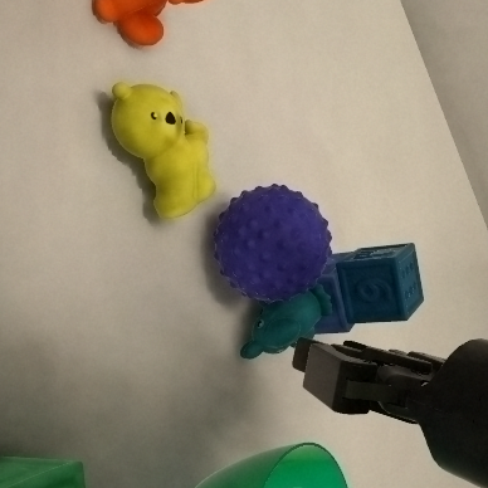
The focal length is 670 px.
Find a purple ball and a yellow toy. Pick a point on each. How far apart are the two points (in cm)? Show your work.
Purple ball: at (263, 257), depth: about 44.7 cm
Yellow toy: at (135, 112), depth: about 38.8 cm
Difference across the image: about 10.7 cm
Depth difference = 44.7 - 38.8 = 5.9 cm
Total distance = sqrt(difference across the image^2 + depth difference^2) = sqrt(10.7^2 + 5.9^2) = 12.2 cm
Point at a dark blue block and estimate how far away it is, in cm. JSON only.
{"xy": [395, 292], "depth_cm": 54.1}
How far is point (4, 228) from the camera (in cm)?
33.3
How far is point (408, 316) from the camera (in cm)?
54.5
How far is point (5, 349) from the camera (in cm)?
32.8
